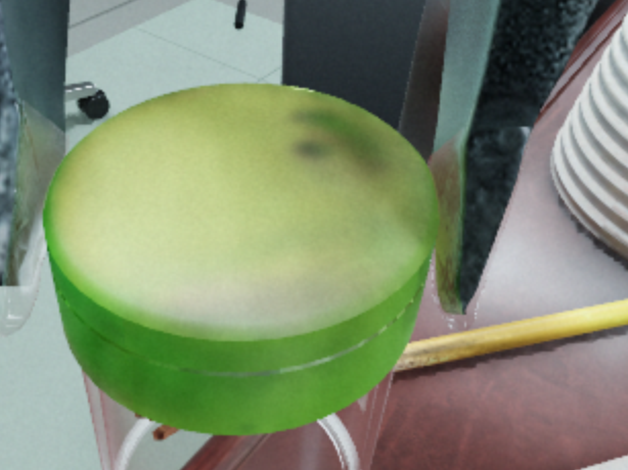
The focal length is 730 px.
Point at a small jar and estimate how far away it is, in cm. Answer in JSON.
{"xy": [189, 231], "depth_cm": 8.3}
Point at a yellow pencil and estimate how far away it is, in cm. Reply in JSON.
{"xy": [432, 354], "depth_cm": 26.7}
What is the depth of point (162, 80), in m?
1.783
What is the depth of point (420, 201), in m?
0.090
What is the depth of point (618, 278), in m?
0.313
